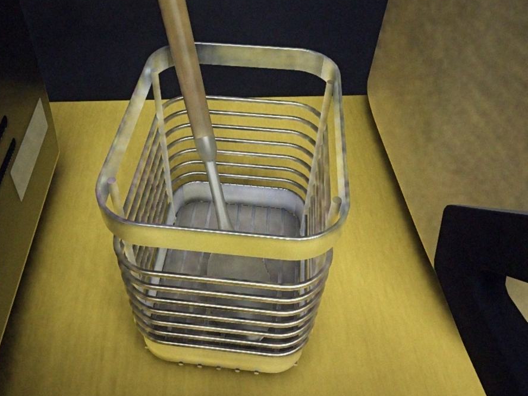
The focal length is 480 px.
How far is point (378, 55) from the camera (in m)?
0.302
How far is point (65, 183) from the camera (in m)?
0.291
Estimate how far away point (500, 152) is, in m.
0.175
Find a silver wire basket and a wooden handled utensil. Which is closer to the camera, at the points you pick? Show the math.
Silver wire basket: at (277, 244), depth ~ 13.4 cm
Wooden handled utensil: at (192, 91), depth ~ 19.3 cm
Compare the depths: 13.4 < 19.3
Closer: silver wire basket
